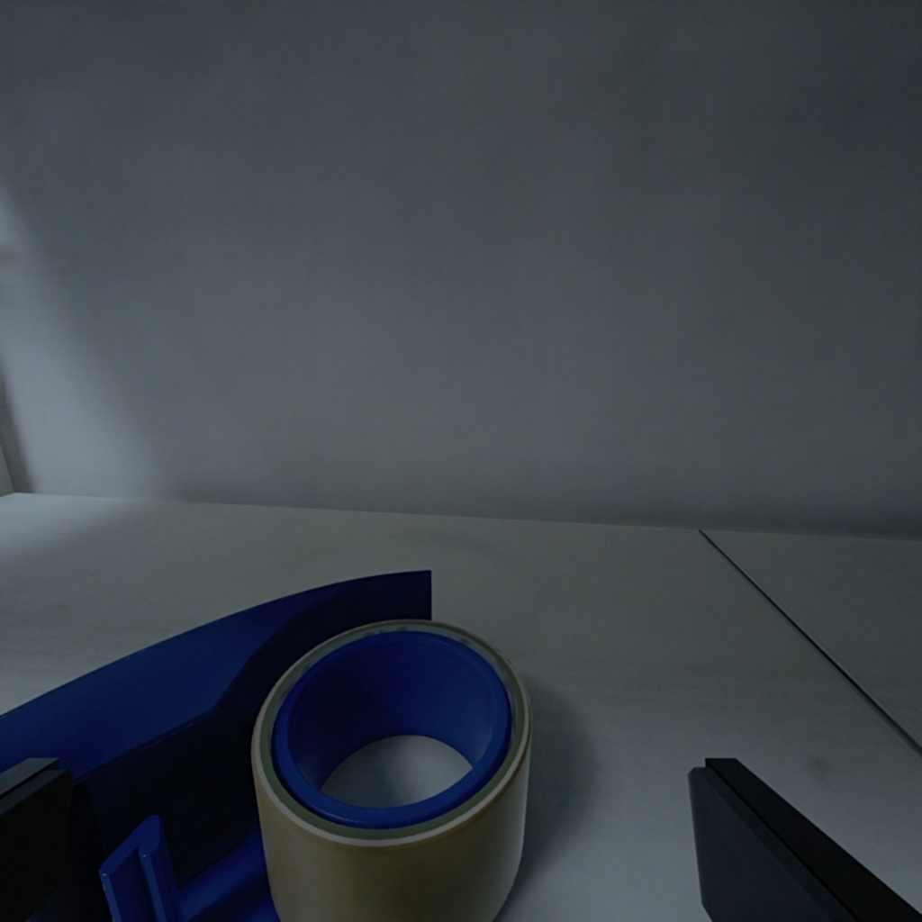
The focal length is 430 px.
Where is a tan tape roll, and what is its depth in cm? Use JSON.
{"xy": [439, 858], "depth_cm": 10.1}
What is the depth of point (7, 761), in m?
0.11
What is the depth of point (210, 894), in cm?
12.7
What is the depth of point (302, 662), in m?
0.15
